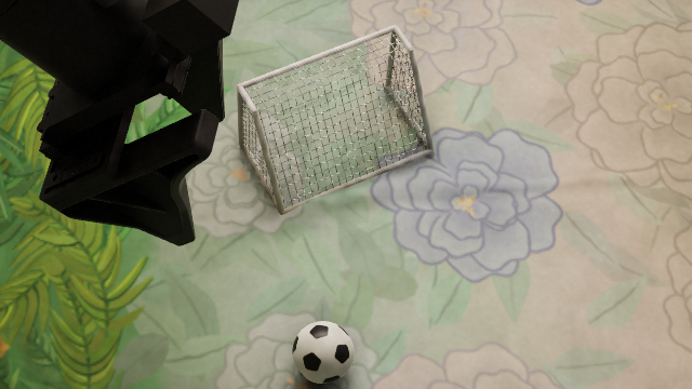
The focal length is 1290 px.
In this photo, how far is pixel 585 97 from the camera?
34.00 inches

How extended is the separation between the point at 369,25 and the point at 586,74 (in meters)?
0.152

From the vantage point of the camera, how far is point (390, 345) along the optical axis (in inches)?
29.73

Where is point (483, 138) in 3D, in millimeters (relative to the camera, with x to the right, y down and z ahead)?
(90, -36, 841)

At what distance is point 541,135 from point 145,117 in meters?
0.259

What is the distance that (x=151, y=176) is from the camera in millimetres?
598

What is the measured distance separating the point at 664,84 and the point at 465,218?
18.0cm

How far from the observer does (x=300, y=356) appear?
0.718 meters

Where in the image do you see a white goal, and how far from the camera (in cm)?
(277, 202), 79.3 cm

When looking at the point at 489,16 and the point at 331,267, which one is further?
the point at 489,16

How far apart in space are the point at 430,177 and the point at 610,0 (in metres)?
0.207

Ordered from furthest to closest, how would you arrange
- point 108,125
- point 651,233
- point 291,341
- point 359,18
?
1. point 359,18
2. point 651,233
3. point 291,341
4. point 108,125

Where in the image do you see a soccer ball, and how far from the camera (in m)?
(317, 345), 0.714 m

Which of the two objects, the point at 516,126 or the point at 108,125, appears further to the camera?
the point at 516,126

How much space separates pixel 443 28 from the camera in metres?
0.890

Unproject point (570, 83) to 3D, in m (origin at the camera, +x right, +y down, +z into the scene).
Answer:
(0.152, -0.075, 0.869)

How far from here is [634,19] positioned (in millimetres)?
904

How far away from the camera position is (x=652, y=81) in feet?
2.868

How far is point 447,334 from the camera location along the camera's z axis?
0.761 metres
